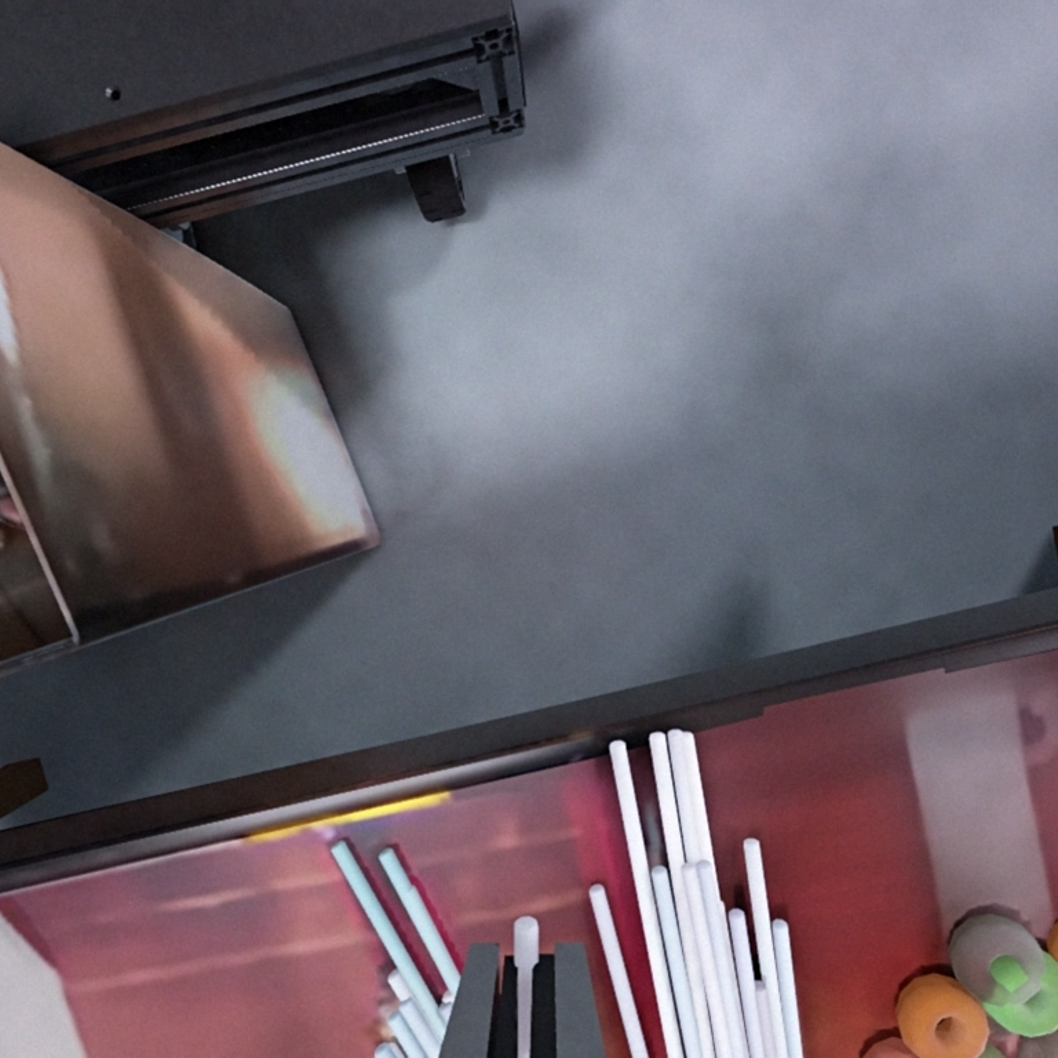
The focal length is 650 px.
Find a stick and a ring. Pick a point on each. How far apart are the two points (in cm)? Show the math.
Stick: at (606, 925), depth ~ 14.1 cm
Ring: at (996, 930), depth ~ 13.6 cm
Difference in the image plane ~ 8.1 cm
Depth difference = 14.1 - 13.6 = 0.5 cm
Straight-line distance = sqrt(difference in the image plane**2 + depth difference**2) = sqrt(8.1**2 + 0.5**2) = 8.1 cm
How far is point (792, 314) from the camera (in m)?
0.759
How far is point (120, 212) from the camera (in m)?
0.480
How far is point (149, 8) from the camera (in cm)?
39.7
